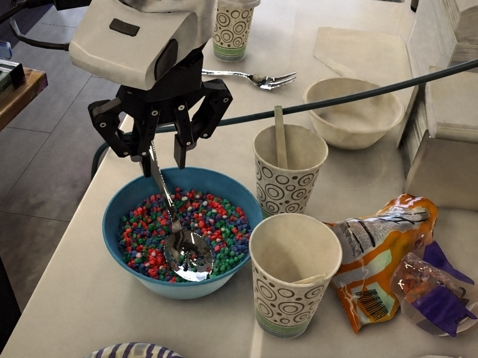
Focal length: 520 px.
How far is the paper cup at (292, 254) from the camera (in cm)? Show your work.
True size: about 12.7 cm
Edge pixels: (256, 321), (313, 217)
Size in pixels = sqrt((313 - 256)^2 + (321 - 217)^2) = 119 px
Distance from the camera = focal length * true size / size in pixels = 520 * 12.7 / 119 = 55.5 cm
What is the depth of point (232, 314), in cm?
55.9
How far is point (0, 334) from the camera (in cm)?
114.1
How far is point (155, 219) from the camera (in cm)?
62.3
